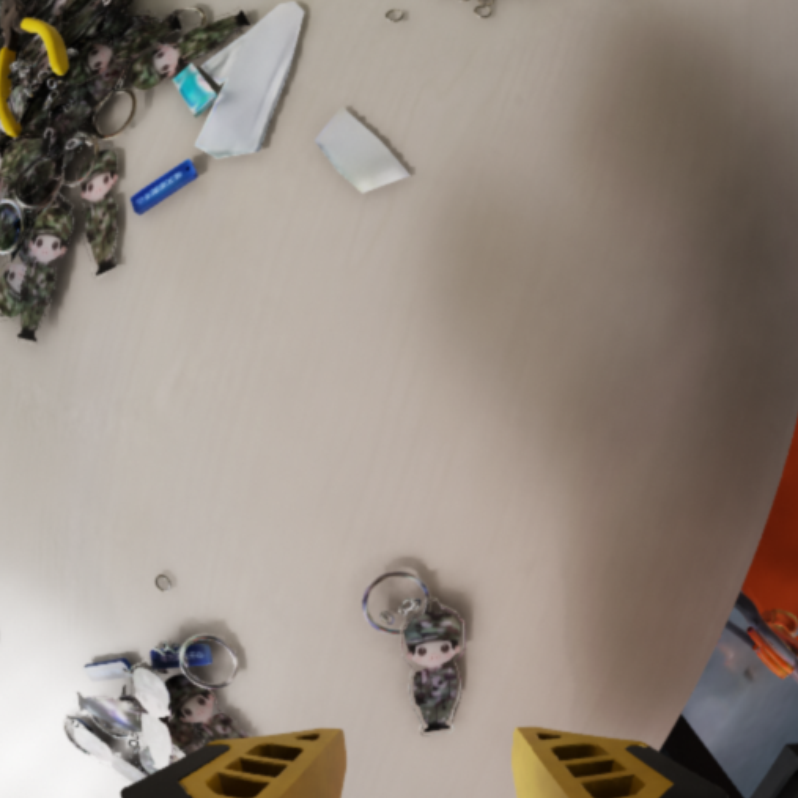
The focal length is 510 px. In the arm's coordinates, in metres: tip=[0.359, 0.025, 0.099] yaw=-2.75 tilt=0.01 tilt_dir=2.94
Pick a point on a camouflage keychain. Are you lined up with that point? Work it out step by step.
Camouflage keychain: pixel (433, 636)
Spot straight below the gripper: (431, 655)
Offset right in the image ≈ 0.000 m
Offset up in the image ≈ 0.009 m
Image right, in the arm's axes = (cos(yaw), sin(yaw)) = (cos(-2.75), sin(-2.75)) = (-0.924, -0.382)
Image up, in the arm's axes = (-sin(yaw), cos(yaw)) = (0.382, -0.924)
Move = offset right · image right + offset up · image up = 0.000 · (-0.924, -0.382) + 0.009 · (0.382, -0.924) = (0.003, -0.008) m
New position = tip + move = (0.359, 0.025) + (0.003, -0.008) = (0.362, 0.017) m
Length of the move = √(0.003² + (-0.008)²) = 0.009 m
Lined up (within 0.02 m)? 0.009 < 0.02, so yes
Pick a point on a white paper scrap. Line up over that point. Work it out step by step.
White paper scrap: pixel (362, 156)
Spot straight below the gripper: (431, 655)
Offset right in the image ≈ -0.025 m
Offset up in the image ≈ 0.181 m
Image right, in the arm's axes = (cos(yaw), sin(yaw)) = (cos(-2.75), sin(-2.75)) = (-0.924, -0.382)
Image up, in the arm's axes = (-sin(yaw), cos(yaw)) = (0.382, -0.924)
Move = offset right · image right + offset up · image up = -0.025 · (-0.924, -0.382) + 0.181 · (0.382, -0.924) = (0.092, -0.158) m
New position = tip + move = (0.359, 0.025) + (0.092, -0.158) = (0.451, -0.133) m
Length of the move = √(0.092² + (-0.158)²) = 0.183 m
Lined up before moving (within 0.02 m)? 0.183 ≥ 0.02, so no
